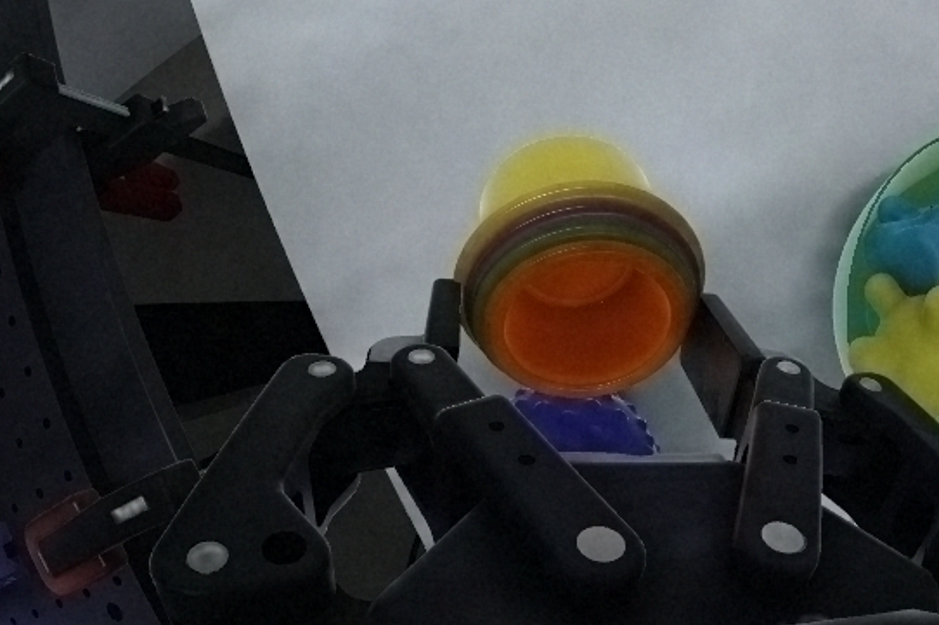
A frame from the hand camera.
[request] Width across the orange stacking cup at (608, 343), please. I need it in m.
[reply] 0.050 m
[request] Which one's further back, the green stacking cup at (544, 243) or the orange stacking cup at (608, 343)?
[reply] The orange stacking cup
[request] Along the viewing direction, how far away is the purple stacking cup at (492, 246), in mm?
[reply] 149 mm
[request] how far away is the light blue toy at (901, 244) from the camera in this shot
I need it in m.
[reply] 0.228 m
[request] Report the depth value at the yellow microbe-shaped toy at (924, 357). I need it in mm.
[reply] 207 mm
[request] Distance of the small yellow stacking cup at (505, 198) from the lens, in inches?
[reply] 6.4 in
